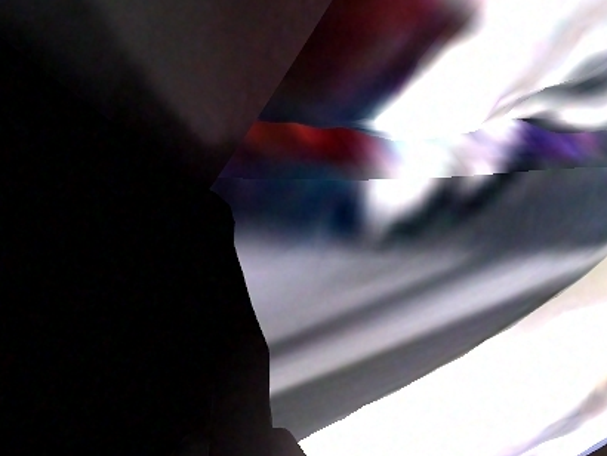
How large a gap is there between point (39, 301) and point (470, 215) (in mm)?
125

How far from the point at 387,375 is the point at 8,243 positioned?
195 mm

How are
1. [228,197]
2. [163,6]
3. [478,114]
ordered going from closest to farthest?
1. [163,6]
2. [228,197]
3. [478,114]

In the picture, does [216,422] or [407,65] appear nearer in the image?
[216,422]

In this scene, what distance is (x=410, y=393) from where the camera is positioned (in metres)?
0.41

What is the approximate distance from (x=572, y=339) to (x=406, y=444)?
0.16 m

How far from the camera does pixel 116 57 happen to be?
77mm

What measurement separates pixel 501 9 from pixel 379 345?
0.11m

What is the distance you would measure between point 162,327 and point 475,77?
9.5 cm

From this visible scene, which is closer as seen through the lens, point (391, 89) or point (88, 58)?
point (88, 58)

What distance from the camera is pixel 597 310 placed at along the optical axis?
1.214ft

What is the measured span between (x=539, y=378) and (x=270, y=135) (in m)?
0.42

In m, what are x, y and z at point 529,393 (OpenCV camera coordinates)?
(0.154, 0.113, 0.509)

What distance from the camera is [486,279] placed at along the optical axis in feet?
0.69

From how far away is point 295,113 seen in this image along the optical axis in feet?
0.47

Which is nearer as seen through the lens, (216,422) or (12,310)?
(12,310)

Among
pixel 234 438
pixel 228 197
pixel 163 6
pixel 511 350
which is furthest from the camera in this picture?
pixel 511 350

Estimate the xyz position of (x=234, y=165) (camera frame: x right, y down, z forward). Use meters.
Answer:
(-0.013, -0.012, 0.134)

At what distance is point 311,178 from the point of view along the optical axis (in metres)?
0.14

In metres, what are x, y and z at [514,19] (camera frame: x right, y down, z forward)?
(0.042, -0.041, 0.147)

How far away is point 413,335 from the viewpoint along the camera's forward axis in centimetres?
22.3

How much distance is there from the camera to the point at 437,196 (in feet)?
0.56

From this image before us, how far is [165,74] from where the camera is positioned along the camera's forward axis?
0.269 ft
